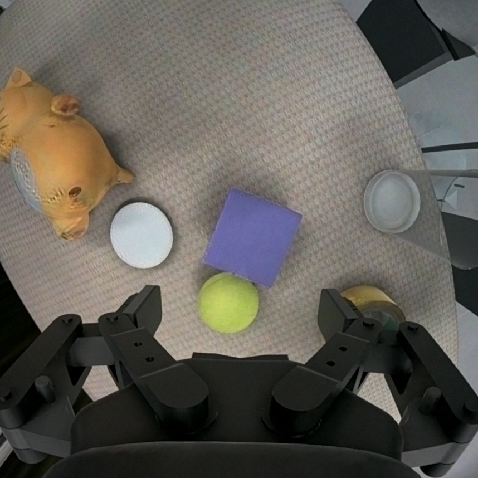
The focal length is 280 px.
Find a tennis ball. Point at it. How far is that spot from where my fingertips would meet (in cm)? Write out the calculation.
Where the fingertips would meet: at (240, 300), depth ≈ 15.2 cm
Tennis ball: at (231, 305), depth ≈ 27.2 cm
Forward = object depth - fingertip depth = 27.2 - 15.2 = 12.0 cm
Right of the fingertips ≈ 0.2 cm
Down from the fingertips ≈ 3.2 cm
Distance = sqrt(forward^2 + right^2 + down^2) = sqrt(12.0^2 + 0.2^2 + 3.2^2) = 12.4 cm
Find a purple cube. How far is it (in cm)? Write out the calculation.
Position in the image: (259, 229)
Opposite edges: (237, 276), (267, 200)
Size in the image = sqrt((267 - 237)^2 + (276 - 200)^2) = 82 px
True size ≈ 7.4 cm
Depth = focal length * true size / size in the image = 280 * 7.4 / 82 = 25.3 cm
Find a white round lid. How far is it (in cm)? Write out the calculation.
Position in the image: (133, 235)
Opposite edges: (141, 202), (141, 267)
Size in the image = 267 - 202 = 65 px
True size ≈ 7.7 cm
Depth = focal length * true size / size in the image = 280 * 7.7 / 65 = 33.2 cm
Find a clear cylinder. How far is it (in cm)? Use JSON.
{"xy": [435, 223], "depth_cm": 15.7}
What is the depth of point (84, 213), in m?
0.278
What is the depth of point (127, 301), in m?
0.133
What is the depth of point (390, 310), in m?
0.271
